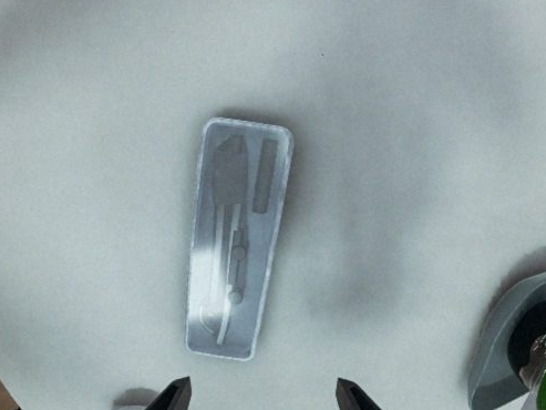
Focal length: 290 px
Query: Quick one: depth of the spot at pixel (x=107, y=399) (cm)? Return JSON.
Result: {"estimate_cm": 17.1}
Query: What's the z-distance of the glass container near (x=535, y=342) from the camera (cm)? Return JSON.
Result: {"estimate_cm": 13.7}
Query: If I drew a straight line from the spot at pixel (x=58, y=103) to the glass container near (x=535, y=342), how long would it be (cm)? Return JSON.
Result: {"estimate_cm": 34.7}
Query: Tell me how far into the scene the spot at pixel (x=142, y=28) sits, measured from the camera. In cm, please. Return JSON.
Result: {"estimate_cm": 12.1}
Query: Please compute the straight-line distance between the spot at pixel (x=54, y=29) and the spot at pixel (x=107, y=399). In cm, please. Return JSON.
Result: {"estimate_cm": 26.3}
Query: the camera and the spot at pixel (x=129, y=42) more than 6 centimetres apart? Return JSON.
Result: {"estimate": true}
